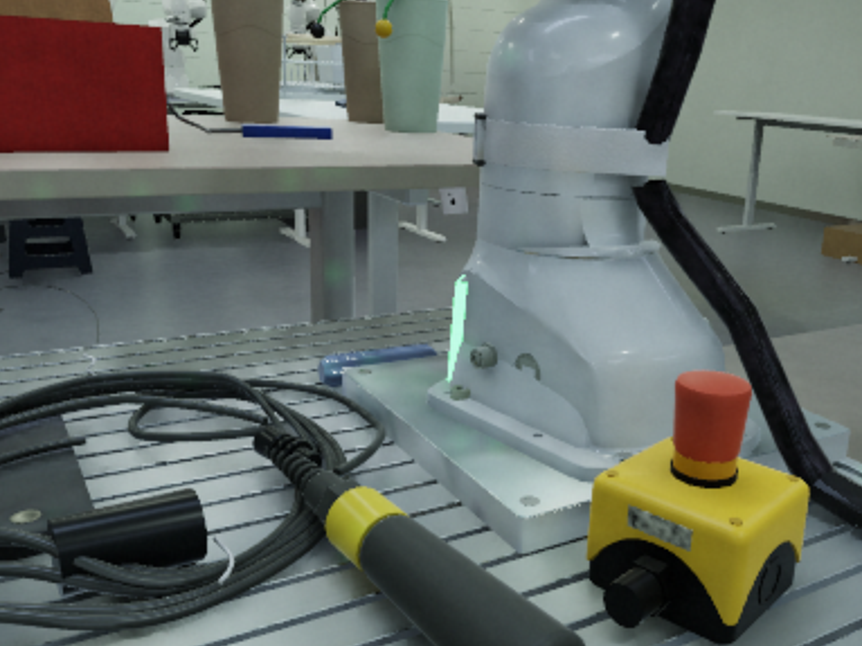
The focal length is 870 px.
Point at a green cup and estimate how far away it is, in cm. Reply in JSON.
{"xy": [399, 82], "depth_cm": 104.2}
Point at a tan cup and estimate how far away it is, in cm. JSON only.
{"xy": [257, 34], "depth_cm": 105.1}
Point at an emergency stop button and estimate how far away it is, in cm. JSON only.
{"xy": [685, 507], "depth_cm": 37.2}
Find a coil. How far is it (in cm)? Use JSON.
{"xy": [118, 563], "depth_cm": 37.2}
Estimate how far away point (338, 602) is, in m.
0.387
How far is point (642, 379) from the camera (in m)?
0.486
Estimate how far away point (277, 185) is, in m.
0.667
